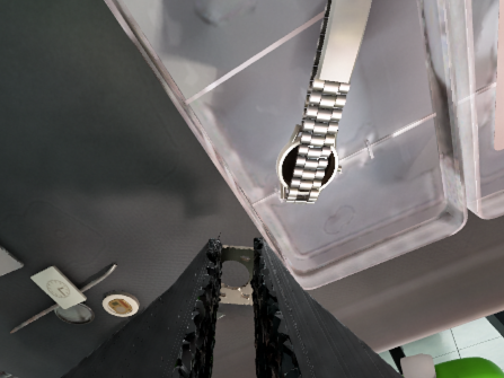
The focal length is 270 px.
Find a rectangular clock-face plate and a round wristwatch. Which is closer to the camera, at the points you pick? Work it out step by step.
Rectangular clock-face plate: pixel (53, 275), depth ≈ 15.5 cm
Round wristwatch: pixel (303, 170), depth ≈ 11.6 cm
Comparison: 11.6 < 15.5
Closer: round wristwatch
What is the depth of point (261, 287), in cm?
7.5
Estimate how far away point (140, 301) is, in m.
0.176
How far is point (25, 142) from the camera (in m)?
0.115
